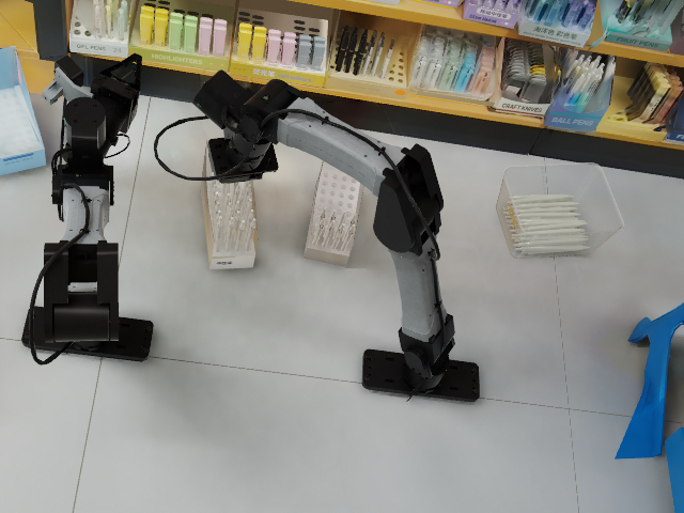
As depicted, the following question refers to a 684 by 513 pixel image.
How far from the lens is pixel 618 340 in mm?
1821

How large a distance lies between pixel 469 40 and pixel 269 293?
0.630 m

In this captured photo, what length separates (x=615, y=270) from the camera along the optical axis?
6.252 ft

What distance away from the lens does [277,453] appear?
1583 mm

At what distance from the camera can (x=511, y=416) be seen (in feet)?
5.566

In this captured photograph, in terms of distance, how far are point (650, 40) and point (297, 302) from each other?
76.6 centimetres

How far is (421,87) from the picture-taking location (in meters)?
1.890

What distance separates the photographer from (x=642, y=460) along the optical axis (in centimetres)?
169.8

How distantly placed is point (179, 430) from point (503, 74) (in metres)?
0.878

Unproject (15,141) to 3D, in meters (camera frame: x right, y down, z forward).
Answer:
(-0.570, -0.201, 1.758)

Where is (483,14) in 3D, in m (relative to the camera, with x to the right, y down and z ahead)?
(0.241, -0.413, 1.716)

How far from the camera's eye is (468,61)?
1.868m

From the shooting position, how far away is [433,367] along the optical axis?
1609 millimetres

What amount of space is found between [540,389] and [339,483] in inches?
15.79

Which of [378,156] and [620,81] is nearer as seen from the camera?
[378,156]

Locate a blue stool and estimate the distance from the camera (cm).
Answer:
(639, 429), 172.5 cm

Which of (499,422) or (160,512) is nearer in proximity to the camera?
(160,512)

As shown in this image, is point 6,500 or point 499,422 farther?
point 499,422
